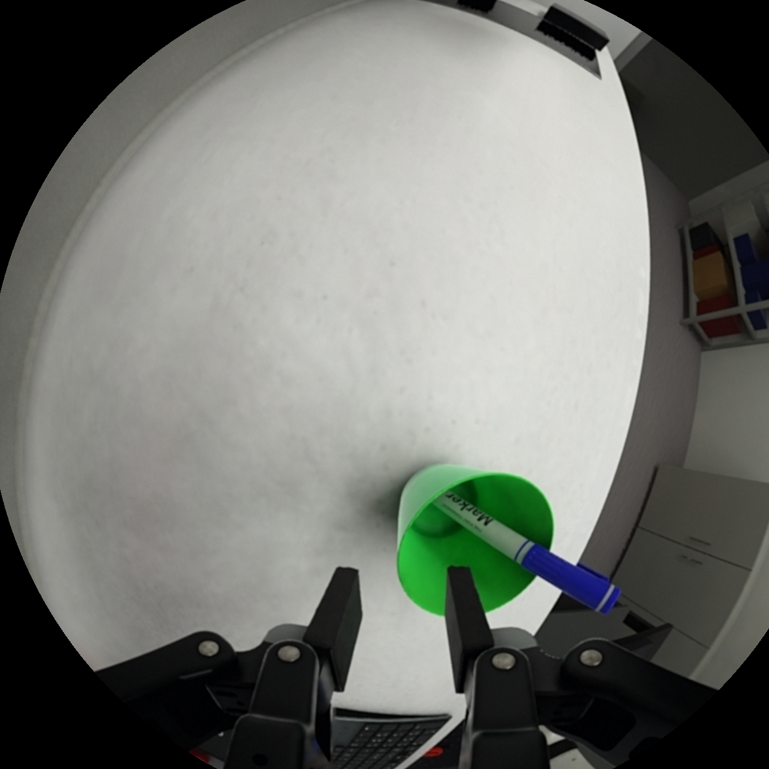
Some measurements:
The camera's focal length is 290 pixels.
the marker located at (x=477, y=521) forward separation from the gripper tips along the gripper's pointing direction (millimetres): 56
the spot at (x=224, y=255) from gripper fingertips (millimetres): 232
fingers to the spot at (x=130, y=238) forward along the gripper's axis (millimetres): 52
delta to the spot at (x=357, y=379) (gripper frame) (millimetres): left by 32, then up by 83, then forward by 95
sideways and up-down gripper shift to the marker located at (x=477, y=521) (millimetres): right by 37, then up by 6
